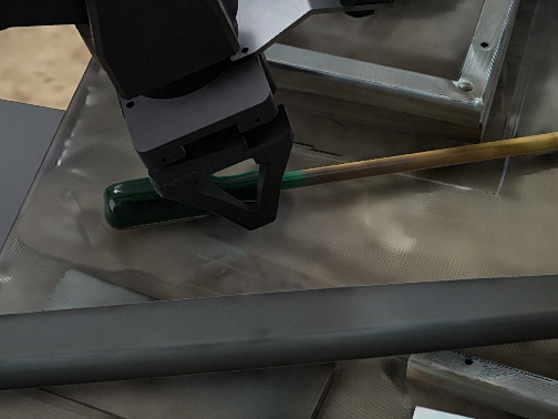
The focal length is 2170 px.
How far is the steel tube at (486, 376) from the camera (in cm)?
98.6
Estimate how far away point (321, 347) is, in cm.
96.7
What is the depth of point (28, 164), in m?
1.913
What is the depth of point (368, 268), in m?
1.038
